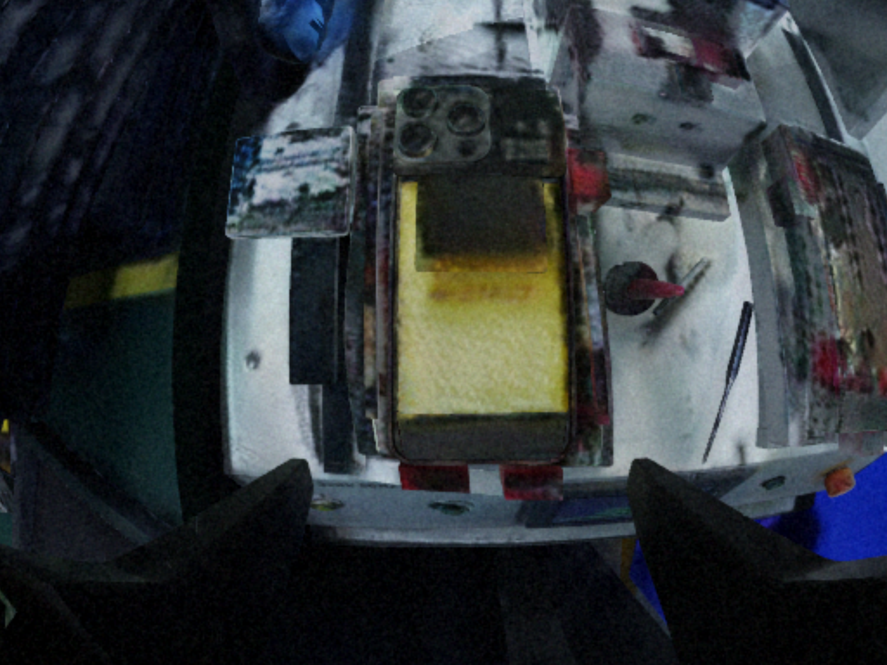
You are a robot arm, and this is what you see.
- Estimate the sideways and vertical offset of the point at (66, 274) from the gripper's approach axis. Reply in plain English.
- The in-plane displacement from the gripper axis to the point at (66, 274) amounts to 20.8 centimetres left and 5.7 centimetres up.
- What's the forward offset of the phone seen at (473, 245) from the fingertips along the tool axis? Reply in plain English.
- The forward distance from the fingertips along the gripper's pointing direction to the phone seen at (473, 245) is 7.4 centimetres.
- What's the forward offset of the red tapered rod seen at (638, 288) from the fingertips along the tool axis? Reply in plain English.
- The forward distance from the fingertips along the gripper's pointing direction to the red tapered rod seen at (638, 288) is 13.0 centimetres.
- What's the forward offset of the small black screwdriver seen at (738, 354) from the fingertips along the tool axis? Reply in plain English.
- The forward distance from the fingertips along the gripper's pointing direction to the small black screwdriver seen at (738, 354) is 13.8 centimetres.
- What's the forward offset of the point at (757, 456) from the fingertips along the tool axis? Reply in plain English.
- The forward distance from the fingertips along the gripper's pointing direction to the point at (757, 456) is 11.6 centimetres.
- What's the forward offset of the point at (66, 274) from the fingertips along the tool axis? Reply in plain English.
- The forward distance from the fingertips along the gripper's pointing direction to the point at (66, 274) is 7.1 centimetres.
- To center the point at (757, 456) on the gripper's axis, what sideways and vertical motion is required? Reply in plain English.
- The sideways and vertical offset from the gripper's axis to the point at (757, 456) is 19.8 centimetres right and 7.9 centimetres down.
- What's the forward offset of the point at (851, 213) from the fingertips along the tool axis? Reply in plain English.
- The forward distance from the fingertips along the gripper's pointing direction to the point at (851, 213) is 11.1 centimetres.
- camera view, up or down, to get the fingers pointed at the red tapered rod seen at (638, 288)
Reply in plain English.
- To face the red tapered rod seen at (638, 288) head-on, the arm should shift in its camera frame up.
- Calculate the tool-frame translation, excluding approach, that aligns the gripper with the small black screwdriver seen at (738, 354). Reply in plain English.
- The sideways and vertical offset from the gripper's axis to the small black screwdriver seen at (738, 354) is 17.4 centimetres right and 1.4 centimetres down.
